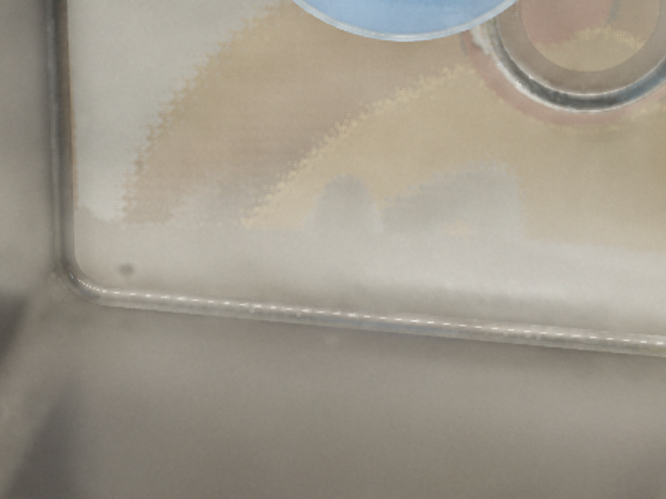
1. camera to the spot at (553, 432) distance pls
Measure in centimetres. Round it. Just the number.
27
2. How far back from the lens is the spot at (404, 449)? Measure in centimetres. Round it. Just the number.
26
3. Find the distance between the spot at (665, 490) and the spot at (188, 43). Measure in centimetres. Round it. Just the number.
12
4. Tell me how far into the scene the spot at (513, 103) sits, measured from the camera. Measure in centimetres. Round it. Just the number.
27
5. What distance separates the spot at (331, 122) from the camera? Measure in centimetres. Round it. Just the number.
27
6. Give me the depth of the spot at (188, 43). Measure in centimetres. Round it. Just the number.
27
7. From this vantage point, how far off is the spot at (665, 490)? Measure in centimetres. Round it. Just the number.
25
